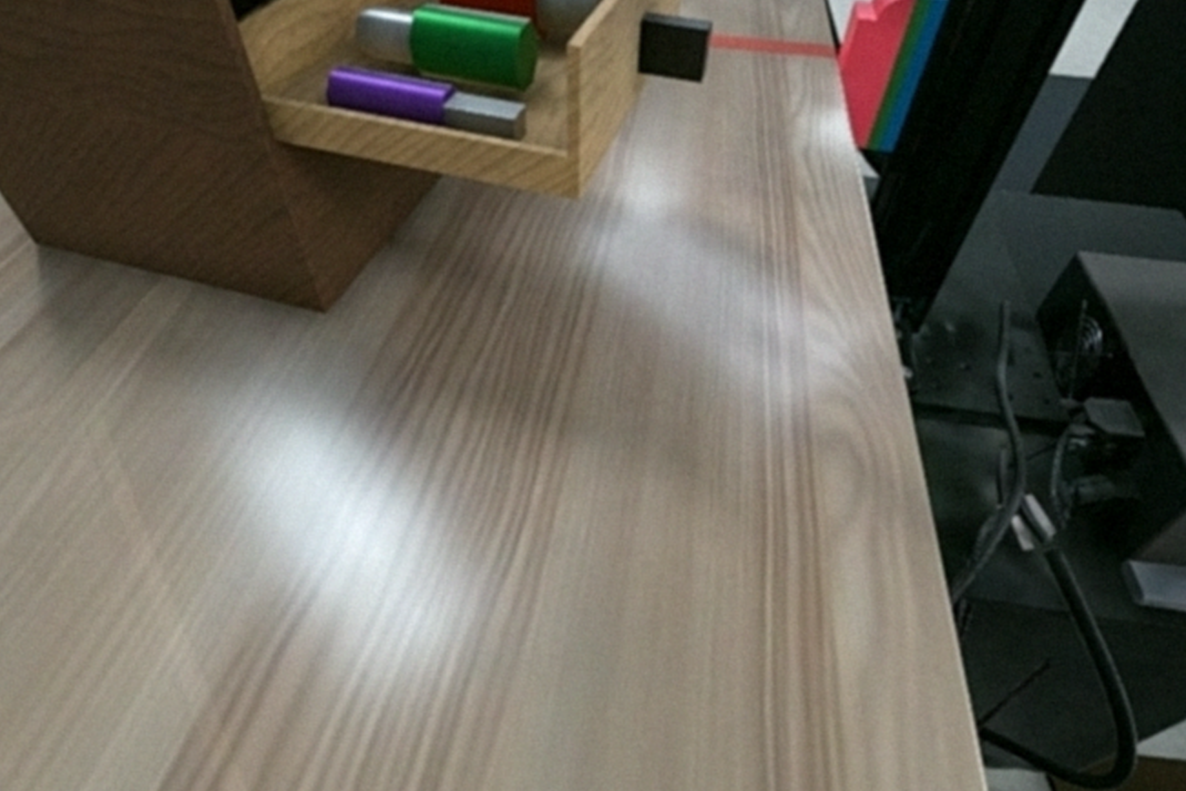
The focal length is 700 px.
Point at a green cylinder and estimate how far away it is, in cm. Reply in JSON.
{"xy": [505, 39], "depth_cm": 23.8}
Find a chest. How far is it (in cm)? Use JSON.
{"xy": [148, 20], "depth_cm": 20.8}
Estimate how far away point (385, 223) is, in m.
0.312
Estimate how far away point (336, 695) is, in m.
0.187
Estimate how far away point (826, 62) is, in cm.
46.2
